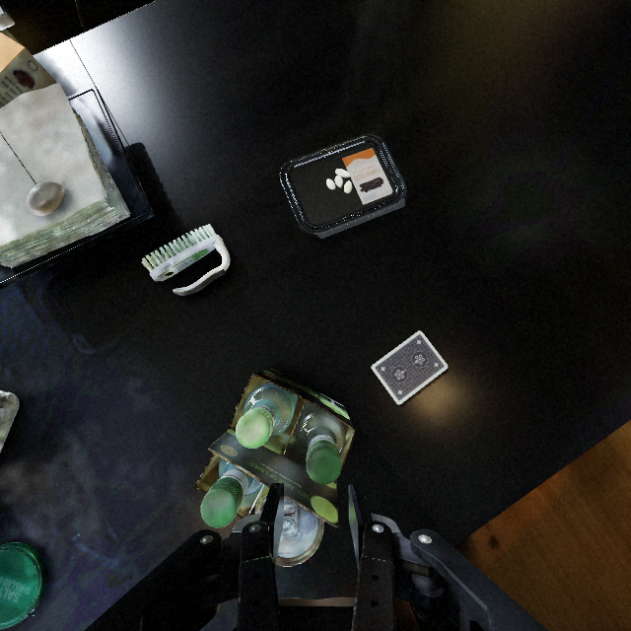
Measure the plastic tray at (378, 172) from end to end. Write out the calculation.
Physical size ≈ 17.6 cm
Endpoints: (289, 205), (395, 164)
Size in pixels = √((395 − 289)² + (205 − 164)²) = 114 px
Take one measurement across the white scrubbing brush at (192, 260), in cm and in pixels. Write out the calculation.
Physical size ≈ 10.2 cm
Endpoints: (159, 280), (223, 243)
Size in pixels = √((223 − 159)² + (280 − 243)²) = 74 px
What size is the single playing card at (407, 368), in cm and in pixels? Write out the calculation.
Physical size ≈ 8.8 cm
Endpoints: (384, 386), (434, 348)
Size in pixels = √((434 − 384)² + (386 − 348)²) = 63 px
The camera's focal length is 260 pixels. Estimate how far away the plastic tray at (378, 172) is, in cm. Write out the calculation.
Depth = focal length × physical size ÷ size in pixels = 260 × 17.6 ÷ 114 = 40.1 cm
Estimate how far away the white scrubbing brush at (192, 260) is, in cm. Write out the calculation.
Depth = focal length × physical size ÷ size in pixels = 260 × 10.2 ÷ 74 = 35.8 cm
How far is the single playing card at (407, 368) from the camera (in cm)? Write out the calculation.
Depth = focal length × physical size ÷ size in pixels = 260 × 8.8 ÷ 63 = 36.3 cm
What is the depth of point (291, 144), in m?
0.415
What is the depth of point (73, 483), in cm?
33.6
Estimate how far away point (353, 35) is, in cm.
44.9
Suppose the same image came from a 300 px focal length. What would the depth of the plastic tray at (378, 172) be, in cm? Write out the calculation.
Depth = focal length × physical size ÷ size in pixels = 300 × 17.6 ÷ 114 = 46.3 cm
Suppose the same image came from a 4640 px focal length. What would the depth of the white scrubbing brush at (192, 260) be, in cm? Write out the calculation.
Depth = focal length × physical size ÷ size in pixels = 4640 × 10.2 ÷ 74 = 639.6 cm
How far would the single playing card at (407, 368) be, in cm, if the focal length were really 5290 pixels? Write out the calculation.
Depth = focal length × physical size ÷ size in pixels = 5290 × 8.8 ÷ 63 = 738.9 cm
